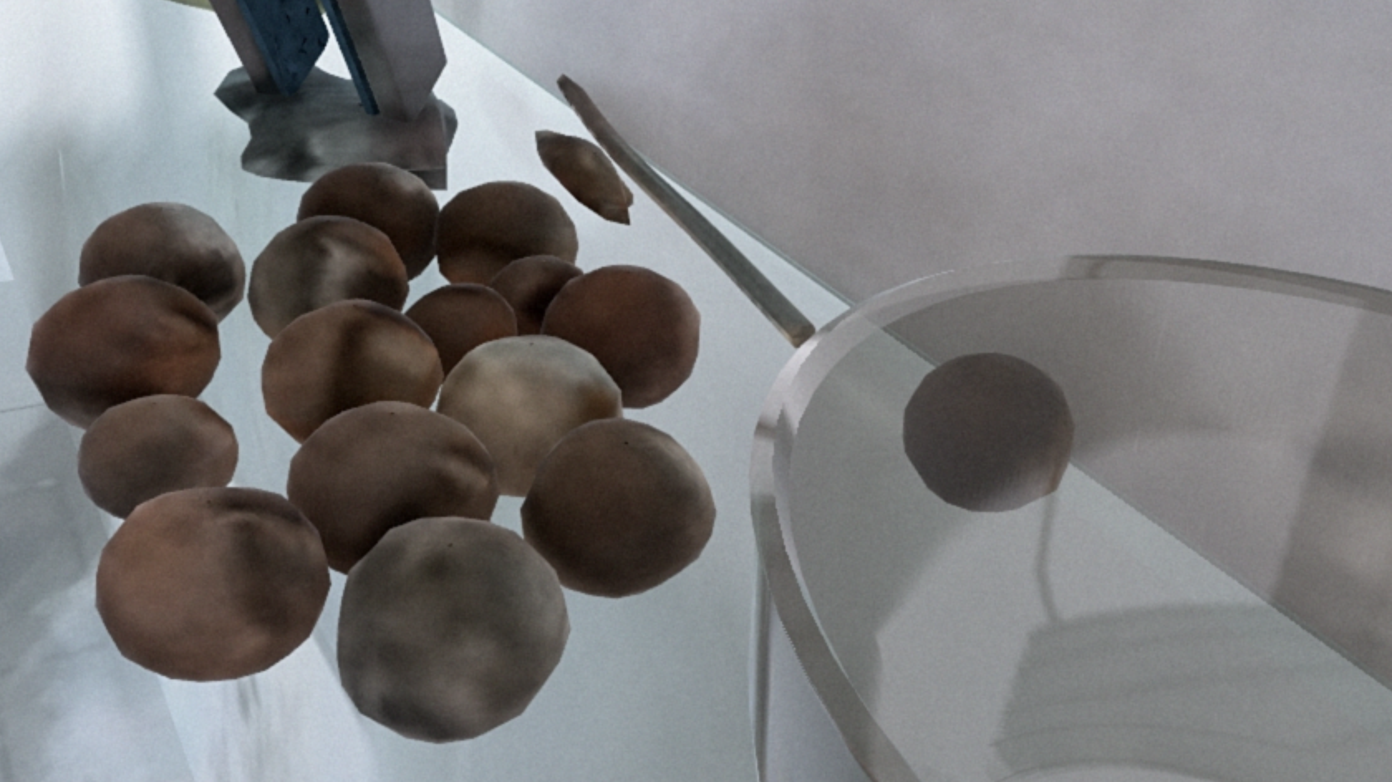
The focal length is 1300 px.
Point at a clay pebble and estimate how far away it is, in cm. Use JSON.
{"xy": [478, 638], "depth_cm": 12.1}
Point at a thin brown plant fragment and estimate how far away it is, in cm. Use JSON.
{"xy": [579, 166], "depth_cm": 24.9}
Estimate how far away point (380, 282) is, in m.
0.186
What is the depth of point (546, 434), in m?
0.157
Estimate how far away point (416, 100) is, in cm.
26.0
